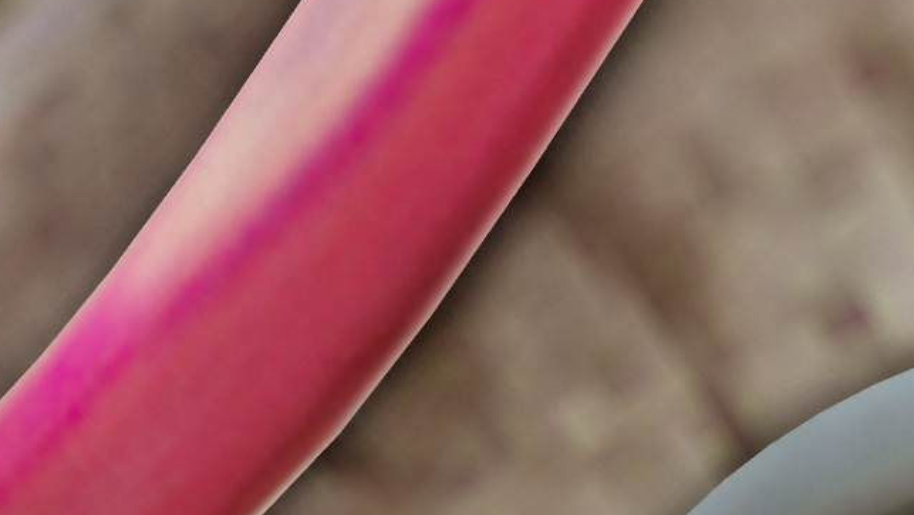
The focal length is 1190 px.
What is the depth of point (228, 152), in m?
0.061
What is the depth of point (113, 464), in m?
0.066
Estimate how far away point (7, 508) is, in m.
0.068
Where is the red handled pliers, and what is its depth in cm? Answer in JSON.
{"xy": [287, 286], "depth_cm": 6.2}
